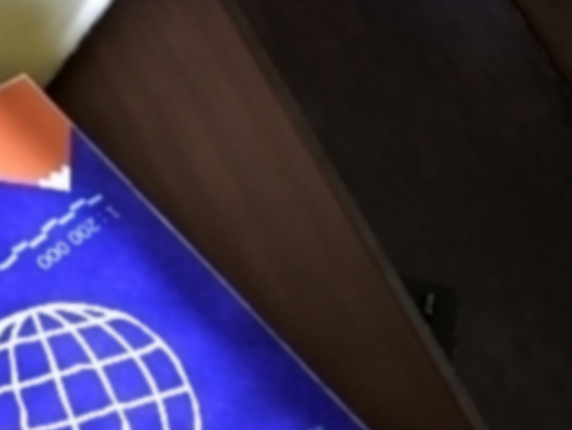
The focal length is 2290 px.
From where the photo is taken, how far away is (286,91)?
655 millimetres

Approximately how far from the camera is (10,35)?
63.7 centimetres

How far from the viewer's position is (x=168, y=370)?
56.8cm

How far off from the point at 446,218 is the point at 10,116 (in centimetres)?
37.0

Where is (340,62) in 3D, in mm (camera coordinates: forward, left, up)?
(965, -23, 64)

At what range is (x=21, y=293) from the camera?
57.1cm

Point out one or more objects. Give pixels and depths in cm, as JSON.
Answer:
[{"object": "paperback book", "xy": [139, 379], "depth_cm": 56.6}]

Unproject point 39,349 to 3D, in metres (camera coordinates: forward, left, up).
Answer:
(0.565, 0.061, -0.033)

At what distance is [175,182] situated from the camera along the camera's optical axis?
628 millimetres

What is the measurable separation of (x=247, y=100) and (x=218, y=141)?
0.64 inches

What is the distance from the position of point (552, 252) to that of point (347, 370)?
0.342 metres

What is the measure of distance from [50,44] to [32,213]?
71 mm

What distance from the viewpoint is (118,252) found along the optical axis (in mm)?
581

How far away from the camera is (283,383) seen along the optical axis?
1.883 ft

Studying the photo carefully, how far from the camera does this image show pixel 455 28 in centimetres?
98.4
